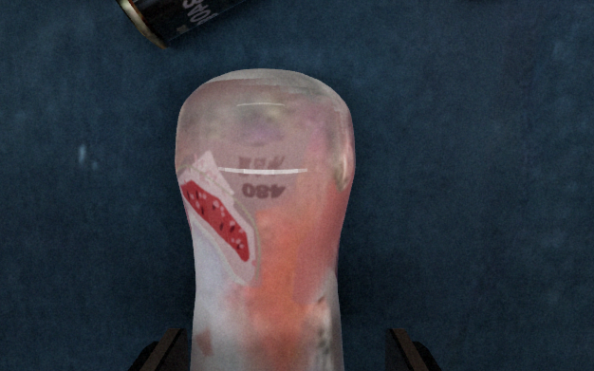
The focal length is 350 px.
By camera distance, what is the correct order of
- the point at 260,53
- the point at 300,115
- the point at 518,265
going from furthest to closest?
the point at 518,265
the point at 260,53
the point at 300,115

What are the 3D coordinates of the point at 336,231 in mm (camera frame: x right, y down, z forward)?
(14, 17, 127)

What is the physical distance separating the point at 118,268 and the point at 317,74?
13.7cm

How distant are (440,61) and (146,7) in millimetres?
130

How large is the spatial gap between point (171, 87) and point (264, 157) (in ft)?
0.280

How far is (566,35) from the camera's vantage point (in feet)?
0.558

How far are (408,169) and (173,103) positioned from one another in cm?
11.9

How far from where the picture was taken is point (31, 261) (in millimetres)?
170

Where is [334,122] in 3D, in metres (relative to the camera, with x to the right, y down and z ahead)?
(0.012, -0.021, 0.115)

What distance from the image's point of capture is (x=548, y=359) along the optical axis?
0.192 meters

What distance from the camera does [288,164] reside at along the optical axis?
4.18 inches

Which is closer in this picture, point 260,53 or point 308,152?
point 308,152

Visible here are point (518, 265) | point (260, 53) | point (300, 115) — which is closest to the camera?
point (300, 115)

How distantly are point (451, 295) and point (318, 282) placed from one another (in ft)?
0.323

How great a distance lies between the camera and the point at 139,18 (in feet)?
0.391

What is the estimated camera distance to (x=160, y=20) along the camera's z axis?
4.97 inches

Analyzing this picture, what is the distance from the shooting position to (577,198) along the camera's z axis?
0.181 metres

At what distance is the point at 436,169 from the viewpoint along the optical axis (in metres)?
0.175

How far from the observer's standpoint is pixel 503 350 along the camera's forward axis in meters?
0.190

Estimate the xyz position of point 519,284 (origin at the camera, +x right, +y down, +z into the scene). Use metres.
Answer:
(0.118, 0.052, 0.185)

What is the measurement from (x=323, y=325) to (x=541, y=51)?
0.543 feet

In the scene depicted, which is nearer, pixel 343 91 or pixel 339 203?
pixel 339 203

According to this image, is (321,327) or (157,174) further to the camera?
(157,174)
